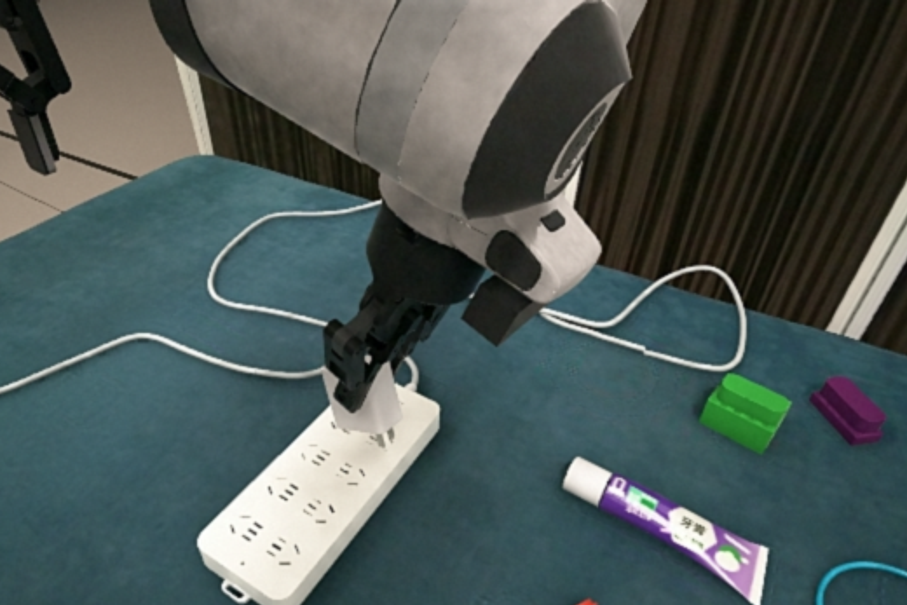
Q1. Would a 7 cm slot accommodate the purple toy block at (850, 412) widthwise?
A1. Yes.

Q2. Identify whichever of the green toy block at (752, 408) and the white power strip at (262, 525) lies farther from the camera.
A2. The green toy block.

Q3. From the camera, how far is the purple toy block at (850, 412)?
A3. 59.7 cm.

